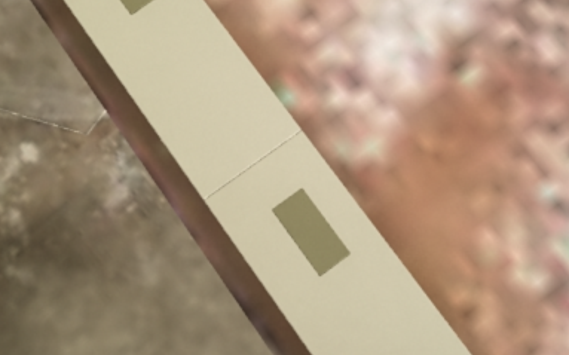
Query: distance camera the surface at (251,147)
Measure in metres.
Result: 0.134 metres.
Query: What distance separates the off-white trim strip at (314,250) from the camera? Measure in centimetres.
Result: 12.9 centimetres.
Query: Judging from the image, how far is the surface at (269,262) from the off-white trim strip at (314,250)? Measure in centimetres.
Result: 0.5 centimetres.
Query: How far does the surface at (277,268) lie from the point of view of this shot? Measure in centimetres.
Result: 12.9 centimetres.
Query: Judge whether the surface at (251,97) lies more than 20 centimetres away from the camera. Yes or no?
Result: No.
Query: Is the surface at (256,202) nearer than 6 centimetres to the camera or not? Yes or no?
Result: No.
